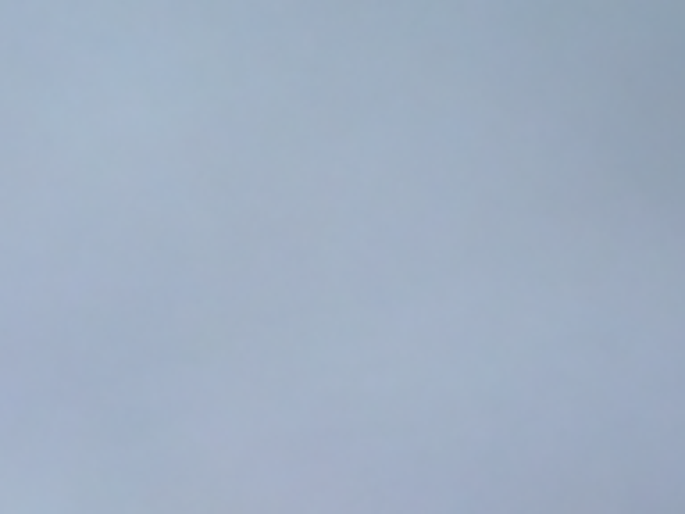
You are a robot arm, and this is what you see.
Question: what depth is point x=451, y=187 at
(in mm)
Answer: Estimated at 761 mm.

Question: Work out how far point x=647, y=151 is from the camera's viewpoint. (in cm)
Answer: Depth: 76.0 cm.

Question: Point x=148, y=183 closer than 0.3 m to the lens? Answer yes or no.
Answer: no

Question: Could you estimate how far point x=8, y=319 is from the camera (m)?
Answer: I'd estimate 0.754 m.

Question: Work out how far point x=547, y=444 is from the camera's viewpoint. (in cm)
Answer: Somewhere near 72.1 cm.

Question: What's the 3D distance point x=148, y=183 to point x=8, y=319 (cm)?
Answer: Looks like 6.0 cm.

